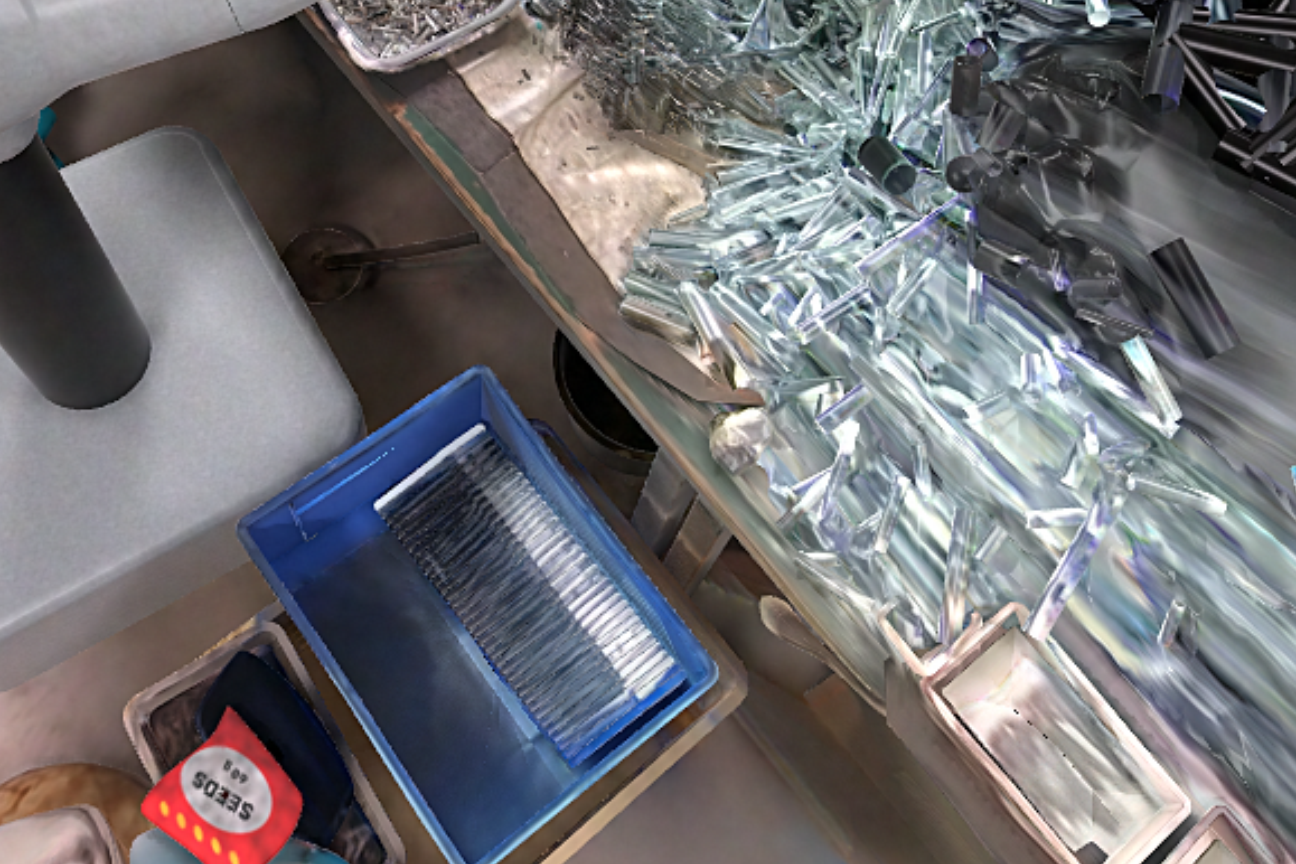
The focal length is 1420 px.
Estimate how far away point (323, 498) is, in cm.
143.4
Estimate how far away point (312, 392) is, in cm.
156.8
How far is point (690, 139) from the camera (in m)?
1.417
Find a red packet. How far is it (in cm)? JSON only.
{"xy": [222, 789], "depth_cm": 130.8}
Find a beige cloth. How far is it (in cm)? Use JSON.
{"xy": [540, 117], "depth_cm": 139.5}
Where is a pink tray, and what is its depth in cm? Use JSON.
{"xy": [1075, 791], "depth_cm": 116.8}
